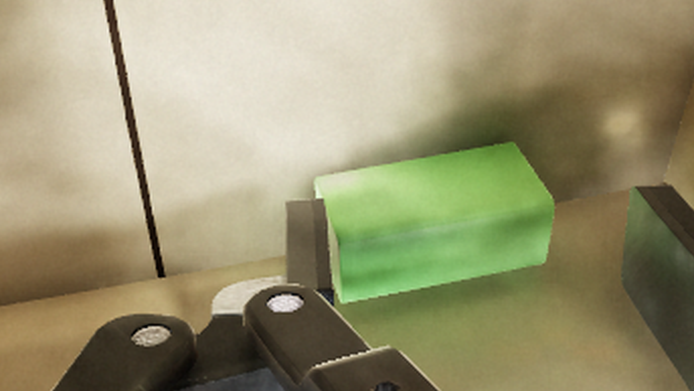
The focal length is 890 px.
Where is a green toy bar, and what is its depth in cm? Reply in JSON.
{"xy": [407, 221], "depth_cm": 16.7}
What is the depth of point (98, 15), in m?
0.148
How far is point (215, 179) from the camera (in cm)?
17.6
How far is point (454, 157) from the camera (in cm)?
18.2
